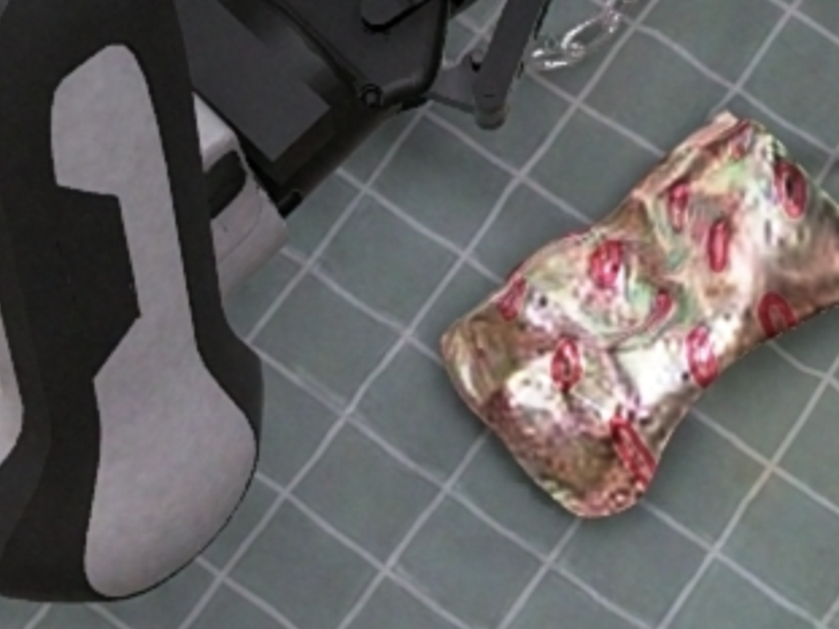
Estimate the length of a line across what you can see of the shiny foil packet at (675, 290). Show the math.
Actual size: about 15.1 cm
Edge pixels: (507, 446), (806, 171)
Apparent size = sqrt((806 - 507)^2 + (446 - 171)^2) = 406 px
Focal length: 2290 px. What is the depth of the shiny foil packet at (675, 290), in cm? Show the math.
Distance from the camera = focal length * actual size / apparent size = 2290 * 15.1 / 406 = 85.2 cm
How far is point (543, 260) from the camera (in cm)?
86.5
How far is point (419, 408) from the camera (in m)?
0.888
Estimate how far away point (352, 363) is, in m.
0.893
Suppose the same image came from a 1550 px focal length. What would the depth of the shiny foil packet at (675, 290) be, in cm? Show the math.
Distance from the camera = focal length * actual size / apparent size = 1550 * 15.1 / 406 = 57.6 cm
